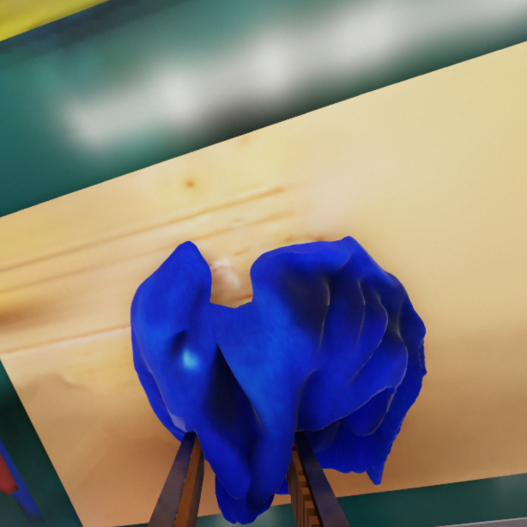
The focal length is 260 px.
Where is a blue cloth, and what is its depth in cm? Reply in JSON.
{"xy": [215, 370], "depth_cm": 10.6}
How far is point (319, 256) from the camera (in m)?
0.12
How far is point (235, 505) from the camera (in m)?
0.07
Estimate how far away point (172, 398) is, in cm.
9.6
